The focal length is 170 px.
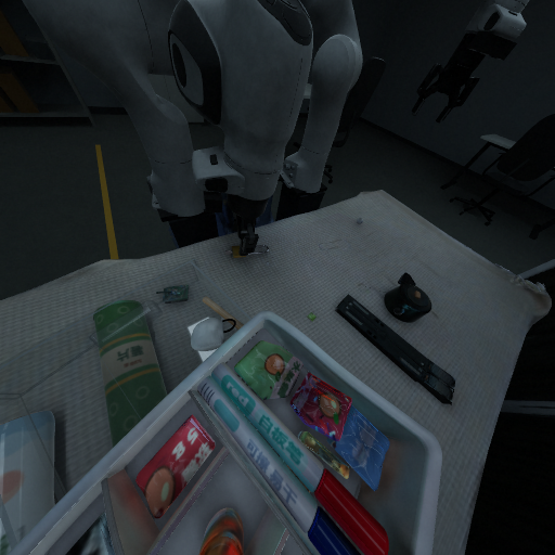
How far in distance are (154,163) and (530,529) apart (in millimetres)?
1401

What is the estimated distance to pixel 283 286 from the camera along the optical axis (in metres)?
0.447

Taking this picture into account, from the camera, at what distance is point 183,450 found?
0.122 metres

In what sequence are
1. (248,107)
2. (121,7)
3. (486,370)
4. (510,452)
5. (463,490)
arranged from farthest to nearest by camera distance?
(510,452)
(486,370)
(463,490)
(121,7)
(248,107)

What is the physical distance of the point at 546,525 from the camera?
459 mm

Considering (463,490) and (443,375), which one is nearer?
(463,490)

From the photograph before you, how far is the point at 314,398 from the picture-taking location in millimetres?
132

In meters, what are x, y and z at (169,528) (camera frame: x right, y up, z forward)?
(-0.055, -0.128, 0.087)

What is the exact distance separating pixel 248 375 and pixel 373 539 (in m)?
0.106

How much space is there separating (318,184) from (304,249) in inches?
14.49

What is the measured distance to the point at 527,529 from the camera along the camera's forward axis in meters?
0.478

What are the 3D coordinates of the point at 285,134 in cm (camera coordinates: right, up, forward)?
(1.0, 17.3, 20.7)

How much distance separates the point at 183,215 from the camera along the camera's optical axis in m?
0.519

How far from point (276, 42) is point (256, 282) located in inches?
14.53

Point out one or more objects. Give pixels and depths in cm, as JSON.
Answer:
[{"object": "blue capped marker", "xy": [269, 470], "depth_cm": 10.5}, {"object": "blue packet", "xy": [373, 449], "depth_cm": 11.8}, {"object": "black folded laptop stand", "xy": [375, 326], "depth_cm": 40.8}, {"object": "red packet", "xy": [168, 474], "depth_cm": 11.4}]

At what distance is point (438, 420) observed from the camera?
0.332 metres

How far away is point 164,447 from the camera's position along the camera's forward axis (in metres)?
0.122

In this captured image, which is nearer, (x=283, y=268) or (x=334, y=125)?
(x=283, y=268)
